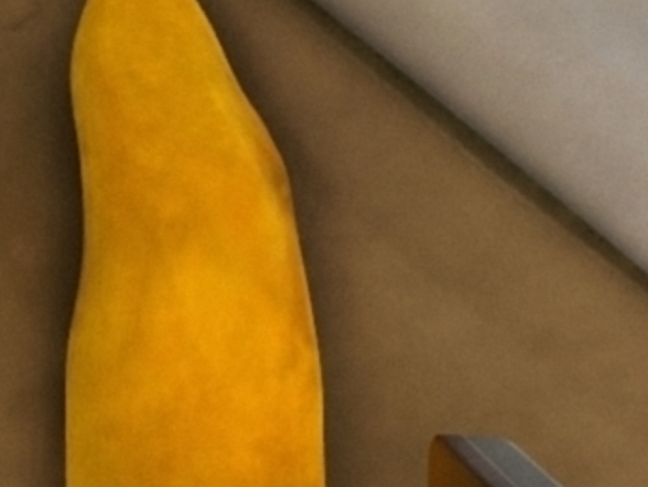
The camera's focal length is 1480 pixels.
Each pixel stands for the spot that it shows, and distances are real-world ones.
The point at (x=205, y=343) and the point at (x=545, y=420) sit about 7.2 centimetres from each other.
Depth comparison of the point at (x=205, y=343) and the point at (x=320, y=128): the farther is the point at (x=320, y=128).
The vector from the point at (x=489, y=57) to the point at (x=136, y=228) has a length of 5.7 centimetres.
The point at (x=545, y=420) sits 24.0 centimetres from the camera.
